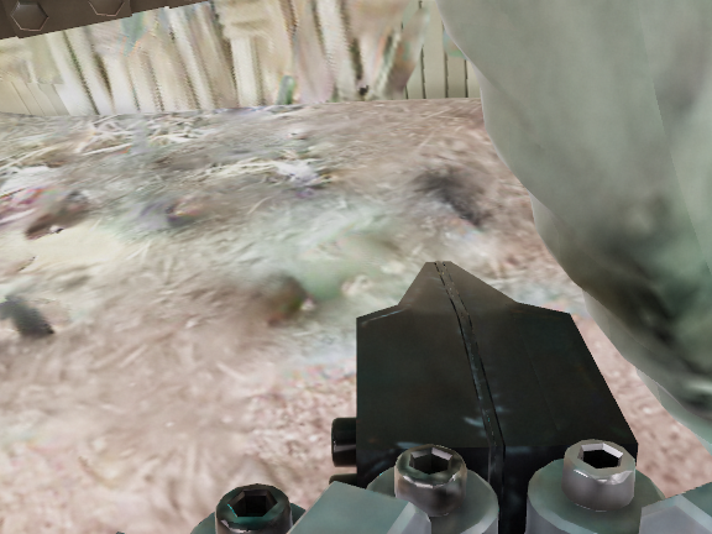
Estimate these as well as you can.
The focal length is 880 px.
What lateral and vertical jog brings the TCP onto the line toward the spot at pixel (6, 10)? Reply in plain English.
6.9 centimetres left and 3.6 centimetres up in the gripper frame.
What lateral and vertical jog brings the TCP onto the line toward the spot at pixel (78, 1)? Reply in plain English.
5.7 centimetres left and 3.8 centimetres up in the gripper frame.
tcp to the spot at pixel (78, 1) along the approach axis, how far
Reply in plain English.
2.6 centimetres forward.
